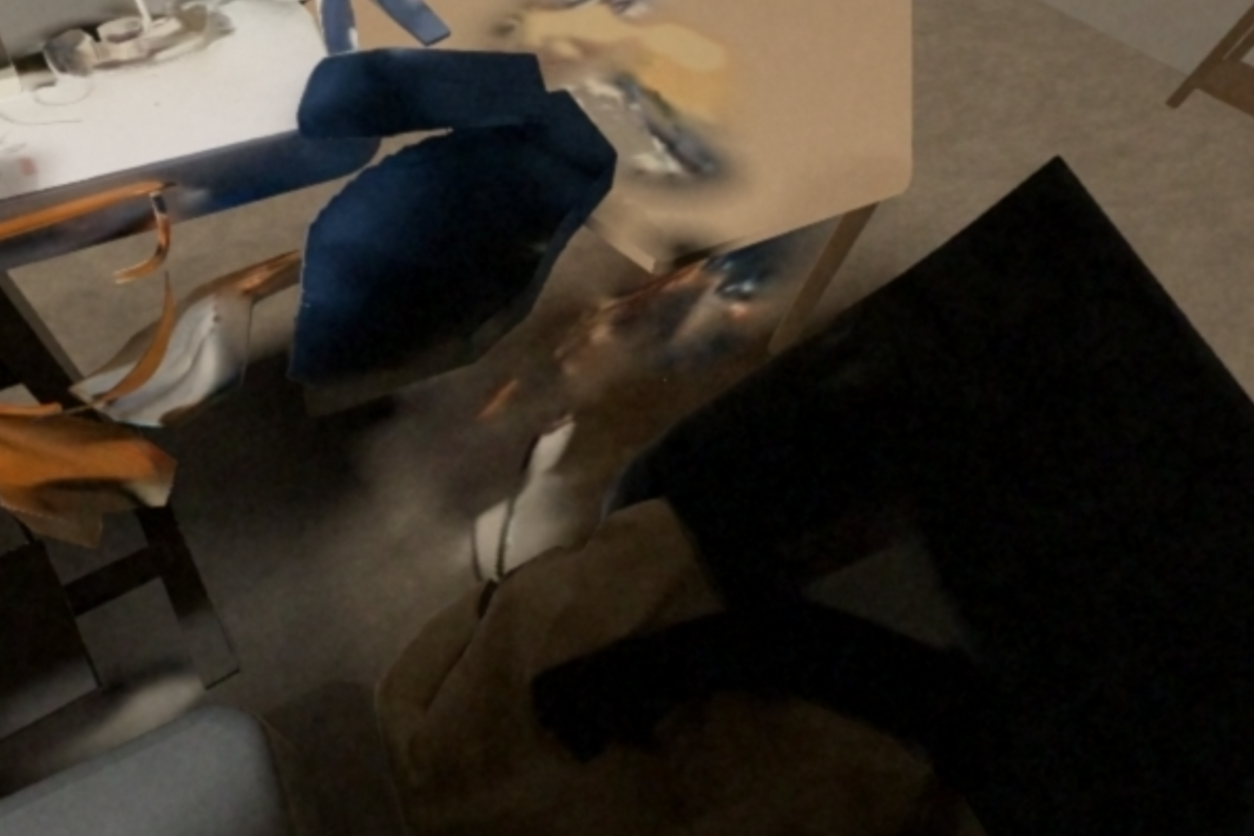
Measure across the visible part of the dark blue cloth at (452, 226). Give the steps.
True size ≈ 21.9 cm
Opposite edges: (447, 372), (460, 51)
Size in the image = √((460 - 447)² + (372 - 51)²) = 321 px
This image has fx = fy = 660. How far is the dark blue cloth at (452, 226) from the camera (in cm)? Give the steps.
Distance from the camera = focal length × true size / size in the image = 660 × 21.9 / 321 = 45.0 cm
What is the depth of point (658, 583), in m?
0.63
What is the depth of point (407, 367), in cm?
47.3
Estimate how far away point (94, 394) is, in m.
0.41
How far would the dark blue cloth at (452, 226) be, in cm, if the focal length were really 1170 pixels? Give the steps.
Distance from the camera = focal length × true size / size in the image = 1170 × 21.9 / 321 = 79.8 cm
